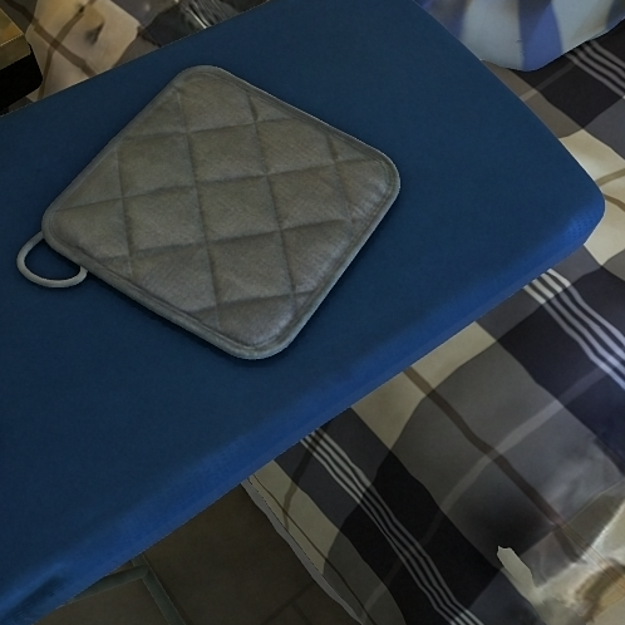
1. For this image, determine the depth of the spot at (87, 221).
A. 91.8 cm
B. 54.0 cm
B.
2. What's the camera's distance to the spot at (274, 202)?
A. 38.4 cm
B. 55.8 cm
B.
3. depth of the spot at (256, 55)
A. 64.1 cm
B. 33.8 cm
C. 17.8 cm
A.
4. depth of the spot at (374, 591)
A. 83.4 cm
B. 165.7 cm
A.
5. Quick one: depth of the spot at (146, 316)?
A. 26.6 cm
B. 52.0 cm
B.
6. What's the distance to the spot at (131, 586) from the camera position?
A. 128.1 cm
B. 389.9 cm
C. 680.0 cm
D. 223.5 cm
A.
